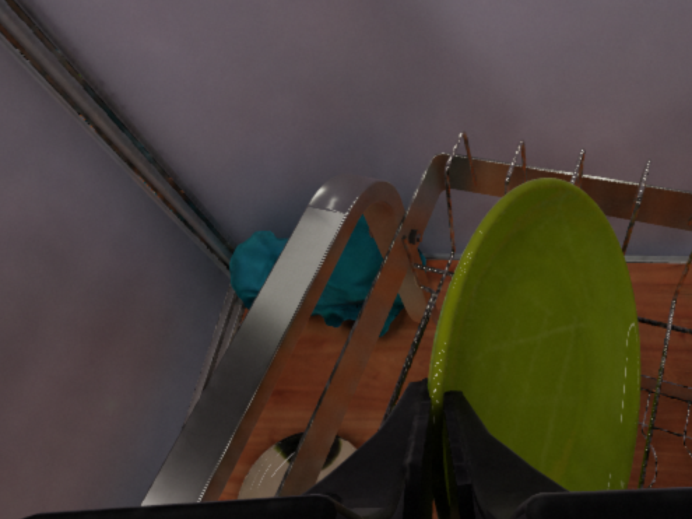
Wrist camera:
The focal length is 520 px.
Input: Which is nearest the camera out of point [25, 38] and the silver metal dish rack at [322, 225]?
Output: The silver metal dish rack at [322, 225]
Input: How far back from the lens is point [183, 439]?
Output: ~18.3 centimeters
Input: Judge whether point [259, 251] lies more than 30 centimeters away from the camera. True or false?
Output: True
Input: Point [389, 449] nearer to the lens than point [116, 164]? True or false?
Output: True
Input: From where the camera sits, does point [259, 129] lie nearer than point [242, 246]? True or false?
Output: True
